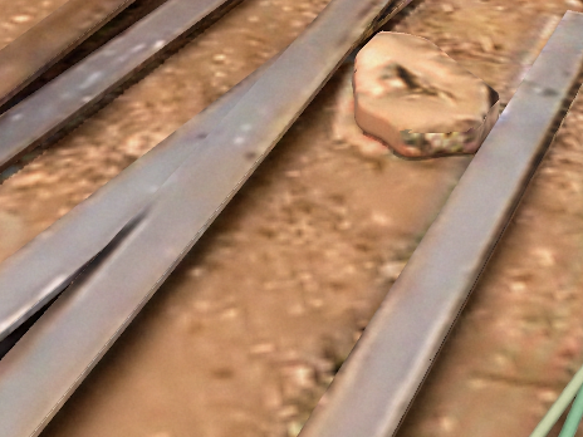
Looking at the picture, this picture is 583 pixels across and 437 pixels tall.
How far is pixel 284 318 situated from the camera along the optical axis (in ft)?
0.783

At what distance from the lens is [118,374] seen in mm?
225

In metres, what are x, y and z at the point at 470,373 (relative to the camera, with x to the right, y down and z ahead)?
(0.044, 0.038, 0.221)

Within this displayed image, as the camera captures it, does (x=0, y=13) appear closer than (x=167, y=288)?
No

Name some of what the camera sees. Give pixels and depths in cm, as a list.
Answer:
- long metal strip [123,57]: 32.2 cm
- tan stone [408,84]: 29.6 cm

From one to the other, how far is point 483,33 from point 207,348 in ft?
0.578

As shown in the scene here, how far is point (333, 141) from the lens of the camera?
0.294 m

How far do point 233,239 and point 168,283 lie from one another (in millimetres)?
24

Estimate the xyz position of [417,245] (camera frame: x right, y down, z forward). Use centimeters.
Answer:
(3.6, 0.8, 25.6)

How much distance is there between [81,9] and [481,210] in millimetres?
170

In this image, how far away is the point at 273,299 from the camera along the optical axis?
0.244m

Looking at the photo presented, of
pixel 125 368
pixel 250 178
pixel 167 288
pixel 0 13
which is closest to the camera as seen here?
pixel 125 368

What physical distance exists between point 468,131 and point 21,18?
184 millimetres

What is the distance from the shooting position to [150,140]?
297mm

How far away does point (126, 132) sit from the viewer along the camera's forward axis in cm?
30.0

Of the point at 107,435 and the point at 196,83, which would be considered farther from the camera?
the point at 196,83

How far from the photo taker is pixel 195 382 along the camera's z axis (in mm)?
223

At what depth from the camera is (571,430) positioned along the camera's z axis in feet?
0.643
